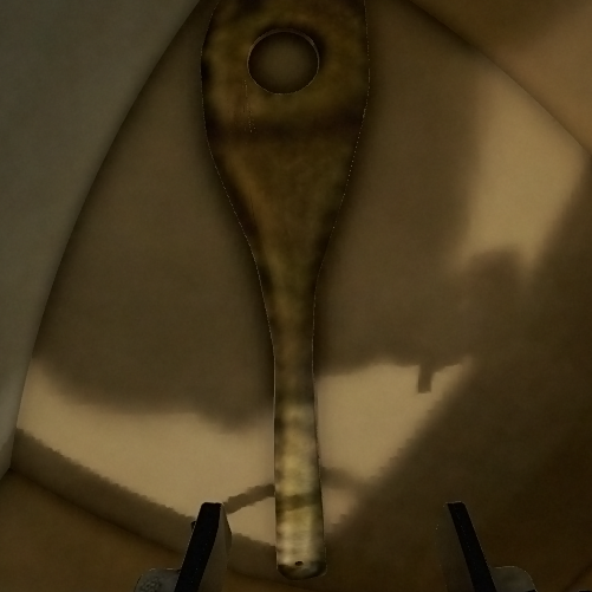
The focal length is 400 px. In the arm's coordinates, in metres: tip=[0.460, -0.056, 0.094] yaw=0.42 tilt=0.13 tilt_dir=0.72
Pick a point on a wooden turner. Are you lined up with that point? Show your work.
Wooden turner: at (299, 196)
Going straight down, the gripper lands at: (318, 424)
Offset right in the picture ~ -0.007 m
Offset up in the picture ~ 0.097 m
Picture right, in the arm's axes = (cos(yaw), sin(yaw)) = (cos(0.42), sin(0.42)) = (0.913, 0.408)
Picture up, in the arm's axes = (-sin(yaw), cos(yaw)) = (-0.408, 0.913)
Move = offset right * picture right + offset up * picture up = -0.007 * (0.913, 0.408) + 0.097 * (-0.408, 0.913) = (-0.046, 0.086) m
Goal = tip + move = (0.460, -0.056) + (-0.046, 0.086) = (0.414, 0.030) m
Distance to move = sqrt((-0.046)**2 + 0.086**2) = 0.098 m
Lined up (within 0.02 m)? 0.098 >= 0.02, so no
